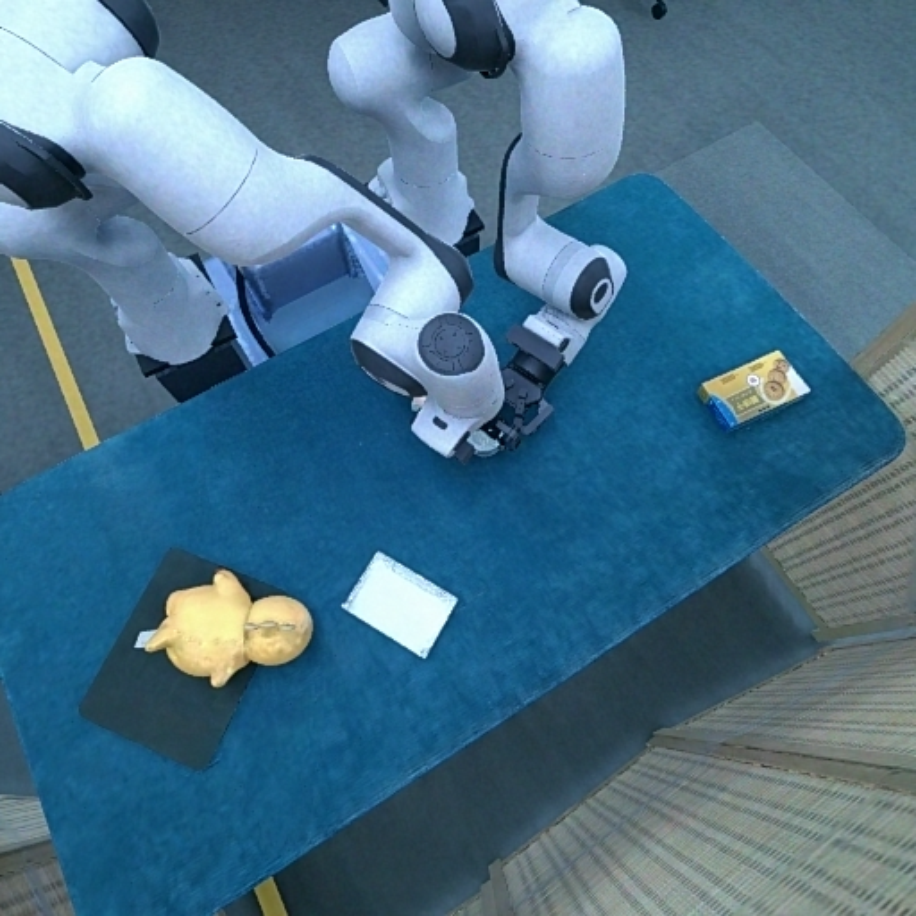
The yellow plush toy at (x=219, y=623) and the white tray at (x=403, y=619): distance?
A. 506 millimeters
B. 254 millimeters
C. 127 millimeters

B.

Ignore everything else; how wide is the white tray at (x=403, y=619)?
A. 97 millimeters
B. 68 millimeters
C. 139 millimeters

A.

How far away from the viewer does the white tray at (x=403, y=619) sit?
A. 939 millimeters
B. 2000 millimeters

A.

